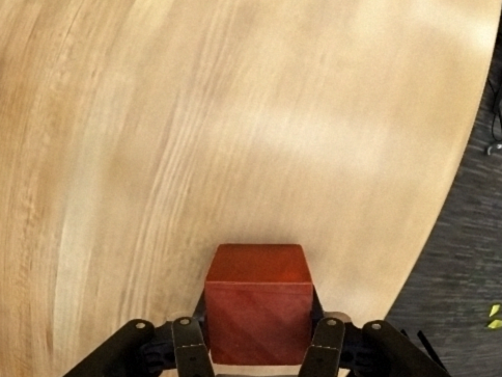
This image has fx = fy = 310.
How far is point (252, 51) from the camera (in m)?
0.164
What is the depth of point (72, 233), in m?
0.186
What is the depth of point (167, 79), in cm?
16.7
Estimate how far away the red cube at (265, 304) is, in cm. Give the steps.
True size: about 4.9 cm
Edge pixels: (205, 304), (311, 304)
Size in pixels = 311 - 205 = 106 px
Distance = focal length * true size / size in pixels = 310 * 4.9 / 106 = 14.3 cm
